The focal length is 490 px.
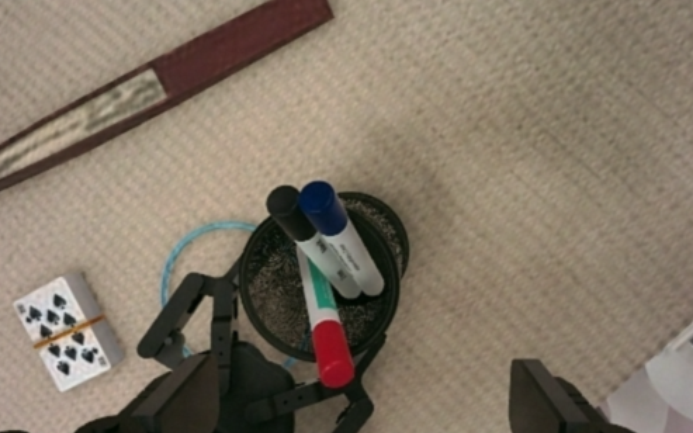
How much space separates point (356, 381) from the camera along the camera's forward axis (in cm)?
30.0

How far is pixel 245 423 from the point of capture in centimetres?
29.1

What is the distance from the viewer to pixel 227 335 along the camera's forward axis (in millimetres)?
297

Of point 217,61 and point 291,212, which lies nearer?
point 291,212

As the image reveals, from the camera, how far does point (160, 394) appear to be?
0.115 meters

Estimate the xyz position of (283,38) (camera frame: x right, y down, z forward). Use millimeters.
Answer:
(-44, -124, 349)

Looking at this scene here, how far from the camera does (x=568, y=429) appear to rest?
0.100 metres

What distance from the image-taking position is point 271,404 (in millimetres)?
288

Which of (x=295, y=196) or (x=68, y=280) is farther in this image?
(x=68, y=280)

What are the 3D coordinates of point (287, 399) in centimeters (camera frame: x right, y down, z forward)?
(-3.5, 11.0, 29.0)

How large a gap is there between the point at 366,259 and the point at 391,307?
0.044 metres

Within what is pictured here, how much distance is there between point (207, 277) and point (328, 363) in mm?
116

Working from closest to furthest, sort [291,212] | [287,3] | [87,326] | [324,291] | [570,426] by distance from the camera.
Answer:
[570,426], [291,212], [324,291], [287,3], [87,326]

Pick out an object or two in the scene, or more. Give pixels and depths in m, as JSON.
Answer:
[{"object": "light blue ring", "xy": [184, 242], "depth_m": 0.386}, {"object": "white marker", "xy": [312, 284], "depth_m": 0.296}, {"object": "dark red strip", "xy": [217, 48], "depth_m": 0.358}]

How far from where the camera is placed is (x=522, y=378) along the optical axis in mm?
126

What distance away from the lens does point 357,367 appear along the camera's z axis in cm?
30.7

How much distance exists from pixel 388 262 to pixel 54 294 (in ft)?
0.977

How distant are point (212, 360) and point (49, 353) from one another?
0.344 metres
